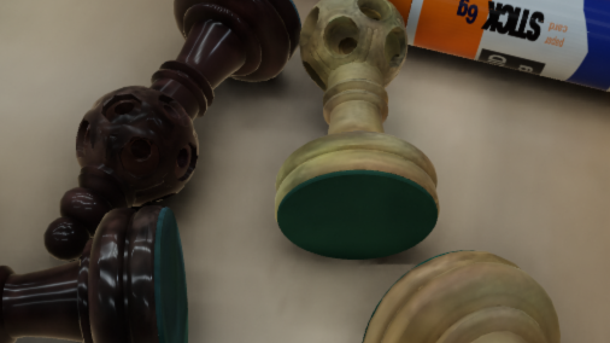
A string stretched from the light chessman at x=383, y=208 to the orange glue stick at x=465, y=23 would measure 61 mm.
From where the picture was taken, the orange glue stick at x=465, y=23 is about 170 mm away.
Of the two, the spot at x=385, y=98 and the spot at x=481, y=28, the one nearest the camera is the spot at x=385, y=98.
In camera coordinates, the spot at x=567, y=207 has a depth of 156 mm.
